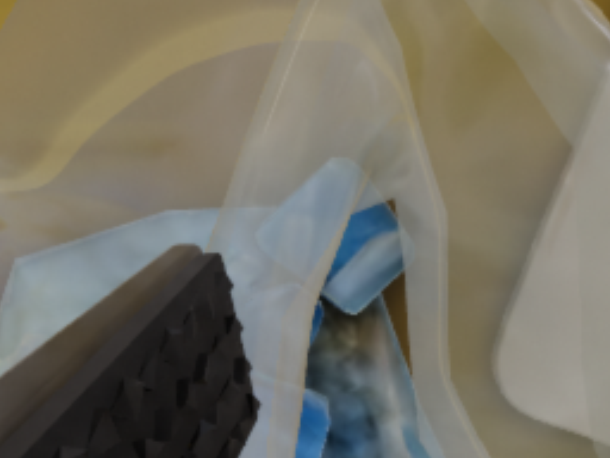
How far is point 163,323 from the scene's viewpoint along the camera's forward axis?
60 mm

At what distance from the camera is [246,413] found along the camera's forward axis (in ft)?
0.245

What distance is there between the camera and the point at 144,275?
0.217ft

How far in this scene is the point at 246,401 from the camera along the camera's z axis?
0.247ft

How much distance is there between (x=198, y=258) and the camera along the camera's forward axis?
7.1 centimetres
